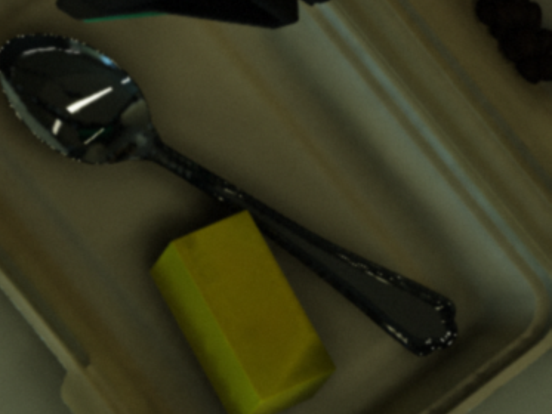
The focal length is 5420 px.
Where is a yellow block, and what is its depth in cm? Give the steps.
Position in the image: (274, 328)
Edge pixels: (193, 231), (291, 406)
Apparent size = sqrt((291 - 193)^2 + (406 - 231)^2) = 201 px
Physical size ≈ 6.3 cm
Distance from the camera = focal length * physical size / apparent size = 5420 * 6.3 / 201 = 169.9 cm
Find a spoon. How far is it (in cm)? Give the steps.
Position in the image: (54, 70)
Edge pixels: (1, 46), (430, 352)
Apparent size = sqrt((430 - 1)^2 + (352 - 46)^2) = 527 px
Physical size ≈ 16.6 cm
Distance from the camera = focal length * physical size / apparent size = 5420 * 16.6 / 527 = 170.7 cm
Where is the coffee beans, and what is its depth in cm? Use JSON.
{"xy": [521, 53], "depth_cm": 172.9}
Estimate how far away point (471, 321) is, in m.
1.72
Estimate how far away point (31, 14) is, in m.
1.74
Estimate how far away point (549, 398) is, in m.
1.72
